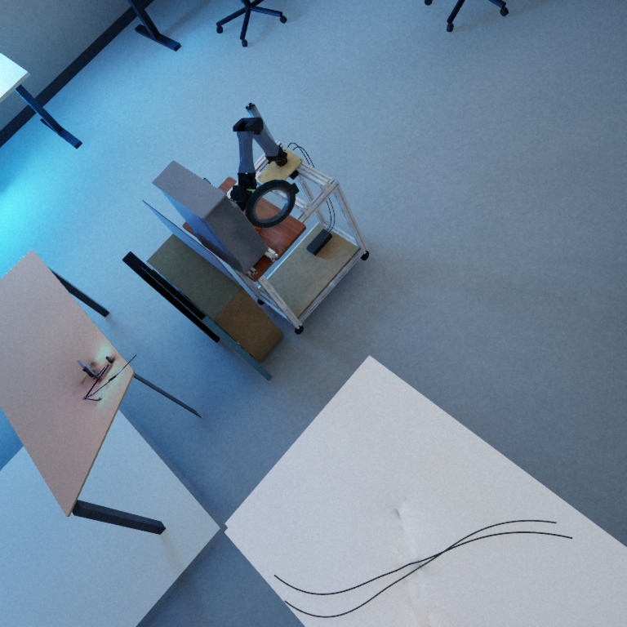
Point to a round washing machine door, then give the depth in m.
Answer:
(267, 213), 2.675 m

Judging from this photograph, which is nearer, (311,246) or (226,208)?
(226,208)

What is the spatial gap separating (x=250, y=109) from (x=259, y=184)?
38.6 centimetres

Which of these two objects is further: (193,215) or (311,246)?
(311,246)

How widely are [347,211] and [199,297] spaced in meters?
0.892

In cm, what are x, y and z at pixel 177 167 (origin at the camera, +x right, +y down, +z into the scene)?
(-59.2, -63.5, 255.8)

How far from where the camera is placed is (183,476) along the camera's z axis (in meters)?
3.255

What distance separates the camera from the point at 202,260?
123.12 inches

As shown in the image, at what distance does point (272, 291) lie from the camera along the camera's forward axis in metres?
3.015

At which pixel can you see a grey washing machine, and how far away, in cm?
(234, 233), 255.4 cm

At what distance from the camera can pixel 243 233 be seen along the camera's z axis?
2.591 m

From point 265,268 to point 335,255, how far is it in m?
0.748

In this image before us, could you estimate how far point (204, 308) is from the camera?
9.785 feet

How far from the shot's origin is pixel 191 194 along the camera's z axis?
8.051ft

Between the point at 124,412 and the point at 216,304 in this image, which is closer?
the point at 216,304

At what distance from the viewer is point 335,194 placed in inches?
116.72

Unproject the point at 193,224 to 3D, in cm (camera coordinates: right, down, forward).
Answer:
(-54.6, -40.4, 268.0)

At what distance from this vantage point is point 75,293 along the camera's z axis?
3.696 metres

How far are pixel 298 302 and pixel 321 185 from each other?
0.756 m
